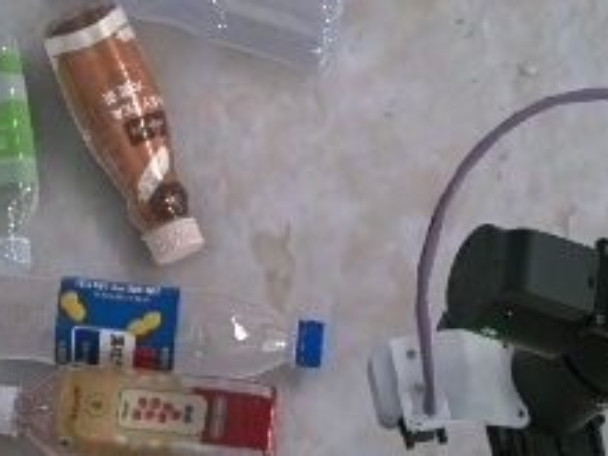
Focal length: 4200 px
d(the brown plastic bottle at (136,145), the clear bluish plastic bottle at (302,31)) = 0.13 m
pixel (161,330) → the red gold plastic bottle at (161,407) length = 0.05 m
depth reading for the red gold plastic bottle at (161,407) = 2.64 m
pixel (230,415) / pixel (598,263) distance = 0.51 m
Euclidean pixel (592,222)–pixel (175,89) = 0.29 m
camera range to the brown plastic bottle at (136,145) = 2.72 m
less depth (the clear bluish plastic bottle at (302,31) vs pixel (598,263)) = pixel (598,263)
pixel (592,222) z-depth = 2.76 m
